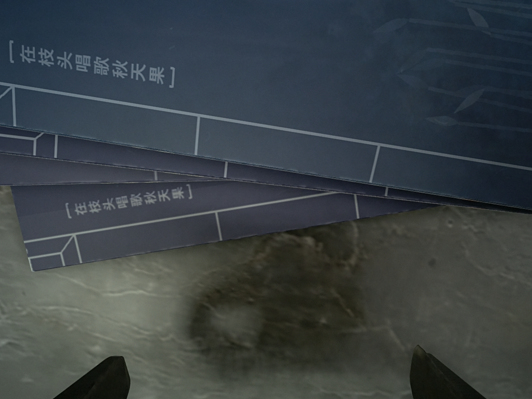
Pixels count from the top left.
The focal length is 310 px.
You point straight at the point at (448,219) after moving 3 inches to the right and 1 inch up.
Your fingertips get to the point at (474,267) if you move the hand 3 inches to the right, 1 inch up and 1 inch forward.
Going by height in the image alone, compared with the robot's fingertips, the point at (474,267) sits higher.
